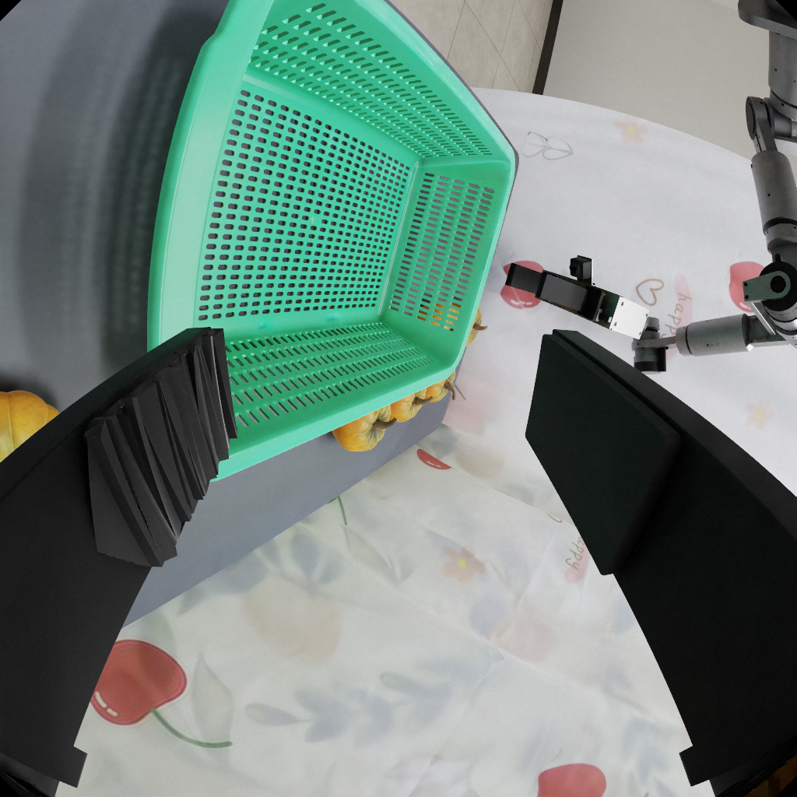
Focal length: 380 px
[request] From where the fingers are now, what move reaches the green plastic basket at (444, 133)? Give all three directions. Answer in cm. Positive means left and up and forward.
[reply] -5.3, 12.6, 27.4
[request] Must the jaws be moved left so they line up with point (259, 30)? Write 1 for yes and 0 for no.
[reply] 1
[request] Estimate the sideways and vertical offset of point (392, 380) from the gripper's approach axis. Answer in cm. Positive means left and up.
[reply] -0.6, -9.3
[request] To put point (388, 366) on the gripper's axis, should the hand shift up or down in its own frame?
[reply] down
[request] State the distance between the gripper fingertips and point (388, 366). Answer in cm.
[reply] 26.0
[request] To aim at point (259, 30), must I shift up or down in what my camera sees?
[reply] up
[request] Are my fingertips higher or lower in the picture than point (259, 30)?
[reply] lower
